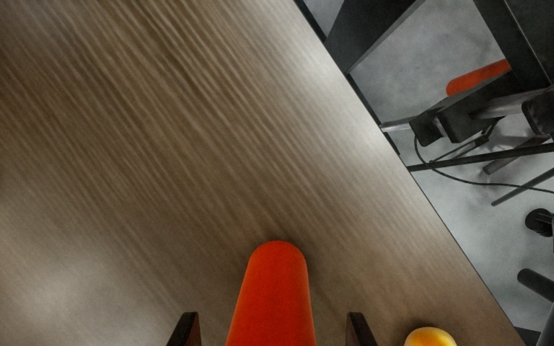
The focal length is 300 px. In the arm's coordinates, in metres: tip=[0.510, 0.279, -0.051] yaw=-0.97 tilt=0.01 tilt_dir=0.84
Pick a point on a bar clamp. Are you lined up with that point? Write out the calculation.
Bar clamp: at (477, 94)
Going straight down, the gripper lands at: (274, 274)
Gap right in the picture ≈ 0.120 m
Gap up in the picture ≈ 0.107 m
Picture right, in the arm's axes = (cos(yaw), sin(yaw)) = (cos(-0.97), sin(-0.97)) = (0.565, -0.825)
Picture up, in the arm's axes = (-sin(yaw), cos(yaw)) = (0.825, 0.565)
Move = gap right × picture right + gap up × picture up = 0.120 × (0.565, -0.825) + 0.107 × (0.825, 0.565) = (0.156, -0.039) m
Goal = tip + move = (0.510, 0.279) + (0.156, -0.039) = (0.666, 0.240) m
Length of the move = √(0.156² + (-0.039)²) = 0.161 m
Lined up (within 0.02 m)? 0.161 ≥ 0.02, so no
